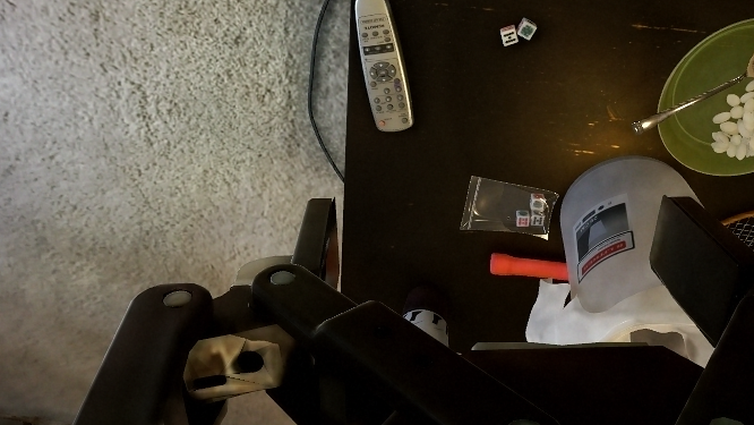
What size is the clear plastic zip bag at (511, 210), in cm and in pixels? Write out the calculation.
True size ≈ 11.1 cm
Edge pixels: (465, 202), (549, 218)
Apparent size = √((549 - 465)² + (218 - 202)²) = 86 px
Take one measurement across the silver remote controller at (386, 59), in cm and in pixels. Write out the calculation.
True size ≈ 4.8 cm
Edge pixels: (362, 64), (404, 56)
Apparent size = √((404 - 362)² + (64 - 56)²) = 43 px
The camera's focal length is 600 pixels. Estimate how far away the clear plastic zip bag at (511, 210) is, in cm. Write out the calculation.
Depth = focal length · true size / apparent size = 600 · 11.1 / 86 = 77.4 cm
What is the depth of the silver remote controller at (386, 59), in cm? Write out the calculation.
Depth = focal length · true size / apparent size = 600 · 4.8 / 43 = 67.0 cm
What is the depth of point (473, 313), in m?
0.905
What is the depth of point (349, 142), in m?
0.765
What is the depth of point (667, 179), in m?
0.683
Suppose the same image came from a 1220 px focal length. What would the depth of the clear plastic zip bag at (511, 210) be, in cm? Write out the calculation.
Depth = focal length · true size / apparent size = 1220 · 11.1 / 86 = 157.5 cm
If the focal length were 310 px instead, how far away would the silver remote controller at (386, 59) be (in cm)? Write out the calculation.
Depth = focal length · true size / apparent size = 310 · 4.8 / 43 = 34.6 cm
